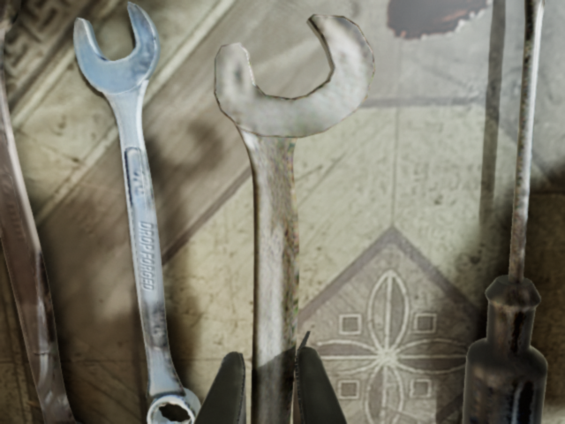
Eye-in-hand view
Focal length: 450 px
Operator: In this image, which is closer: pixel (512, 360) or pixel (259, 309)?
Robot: Pixel (259, 309).
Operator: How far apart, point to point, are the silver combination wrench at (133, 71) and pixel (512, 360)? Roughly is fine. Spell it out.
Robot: Seventeen centimetres.
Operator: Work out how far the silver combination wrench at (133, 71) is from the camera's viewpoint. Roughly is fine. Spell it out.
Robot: Sixteen centimetres.
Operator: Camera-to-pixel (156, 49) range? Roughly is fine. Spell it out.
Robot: Sixteen centimetres.
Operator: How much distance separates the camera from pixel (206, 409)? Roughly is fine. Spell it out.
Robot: Eight centimetres.
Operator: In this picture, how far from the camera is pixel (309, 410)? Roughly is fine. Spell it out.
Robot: Eight centimetres.
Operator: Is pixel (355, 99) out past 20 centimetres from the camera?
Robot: Nope.
